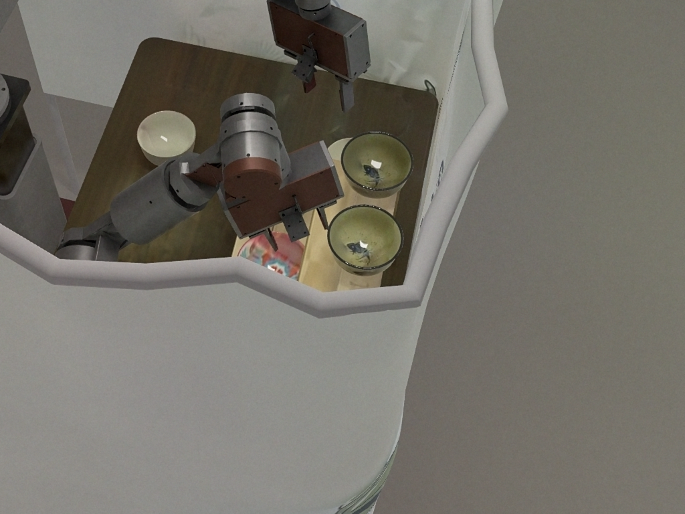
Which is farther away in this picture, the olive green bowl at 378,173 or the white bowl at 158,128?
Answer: Farther: the white bowl
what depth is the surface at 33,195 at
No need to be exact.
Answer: Around 6 feet.
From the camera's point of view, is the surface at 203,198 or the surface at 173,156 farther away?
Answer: The surface at 173,156 is deeper.
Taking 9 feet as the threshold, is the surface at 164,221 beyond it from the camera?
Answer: no
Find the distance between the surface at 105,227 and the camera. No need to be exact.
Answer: The surface at 105,227 sits about 4 feet away.
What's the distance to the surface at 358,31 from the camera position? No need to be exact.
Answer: 5 feet, roughly.
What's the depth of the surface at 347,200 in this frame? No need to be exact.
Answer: It's 6 feet away.
